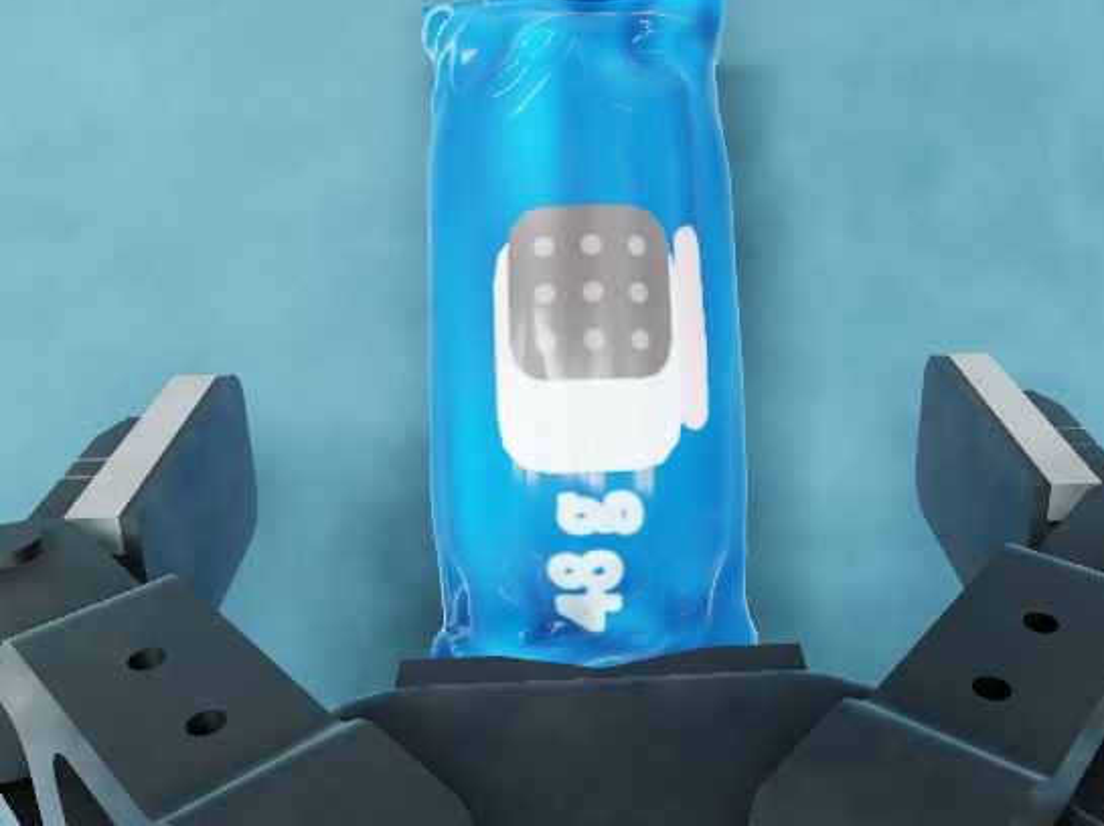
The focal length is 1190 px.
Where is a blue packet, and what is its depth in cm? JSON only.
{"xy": [531, 197], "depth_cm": 14.9}
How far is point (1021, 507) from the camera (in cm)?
11.8
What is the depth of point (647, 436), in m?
0.15
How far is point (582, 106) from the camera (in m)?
0.15
